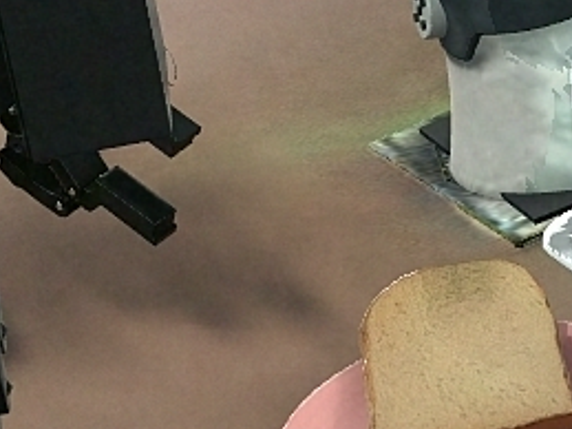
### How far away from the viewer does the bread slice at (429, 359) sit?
1.75 m.

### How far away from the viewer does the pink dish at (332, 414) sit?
1.76 m.

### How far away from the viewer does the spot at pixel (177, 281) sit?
1.98 m.

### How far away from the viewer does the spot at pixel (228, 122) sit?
2.17 m.

